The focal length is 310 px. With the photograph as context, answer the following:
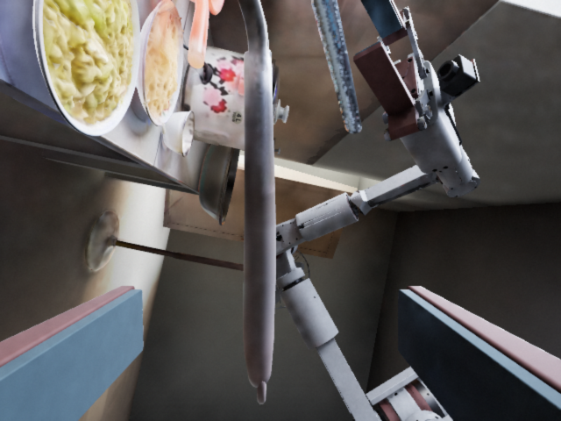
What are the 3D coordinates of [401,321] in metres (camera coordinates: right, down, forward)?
(0.037, 0.033, 0.094)

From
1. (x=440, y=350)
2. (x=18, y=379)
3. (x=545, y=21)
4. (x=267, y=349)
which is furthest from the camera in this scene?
(x=545, y=21)

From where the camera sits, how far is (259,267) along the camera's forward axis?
14.0 centimetres

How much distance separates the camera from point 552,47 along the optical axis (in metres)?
0.69

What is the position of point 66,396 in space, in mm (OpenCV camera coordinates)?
(-43, 37, 62)

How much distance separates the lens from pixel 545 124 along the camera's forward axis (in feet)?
3.42

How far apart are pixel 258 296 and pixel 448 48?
0.86m

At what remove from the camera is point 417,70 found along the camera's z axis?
296mm

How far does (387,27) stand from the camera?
0.941 ft

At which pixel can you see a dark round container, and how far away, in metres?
(219,197), 1.146 metres

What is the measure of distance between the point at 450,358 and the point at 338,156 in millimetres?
1958

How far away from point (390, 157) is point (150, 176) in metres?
1.27

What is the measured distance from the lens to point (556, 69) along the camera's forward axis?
76.1 centimetres

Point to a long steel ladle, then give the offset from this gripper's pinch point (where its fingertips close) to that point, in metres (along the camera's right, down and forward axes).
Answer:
(327,22), offset (0.039, -0.177, 0.127)

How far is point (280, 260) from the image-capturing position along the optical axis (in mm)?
611

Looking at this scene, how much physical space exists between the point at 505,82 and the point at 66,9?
3.296 feet

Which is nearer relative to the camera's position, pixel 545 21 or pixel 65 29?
pixel 65 29

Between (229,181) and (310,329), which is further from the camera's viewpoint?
(229,181)

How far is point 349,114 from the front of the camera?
0.33 meters
